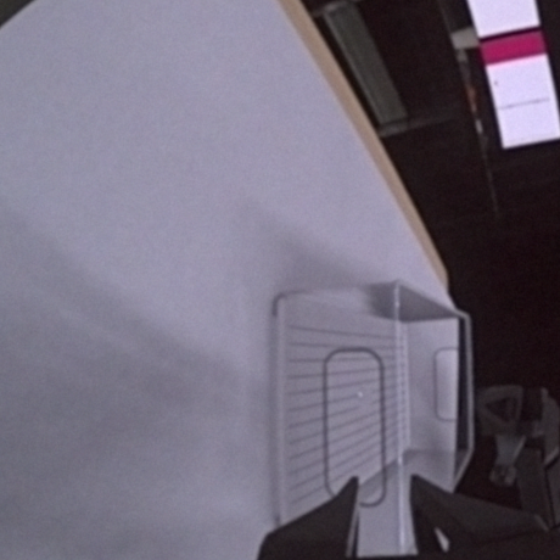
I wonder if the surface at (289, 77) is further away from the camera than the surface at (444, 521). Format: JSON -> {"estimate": true}
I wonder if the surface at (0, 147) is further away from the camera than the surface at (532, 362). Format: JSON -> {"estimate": false}
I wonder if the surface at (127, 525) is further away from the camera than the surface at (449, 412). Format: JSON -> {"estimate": false}
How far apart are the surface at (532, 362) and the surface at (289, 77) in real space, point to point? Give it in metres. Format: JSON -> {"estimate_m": 1.739}
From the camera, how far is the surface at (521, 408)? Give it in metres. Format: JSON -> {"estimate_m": 0.413}
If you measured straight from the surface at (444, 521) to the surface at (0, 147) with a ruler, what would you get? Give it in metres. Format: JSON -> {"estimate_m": 0.179}
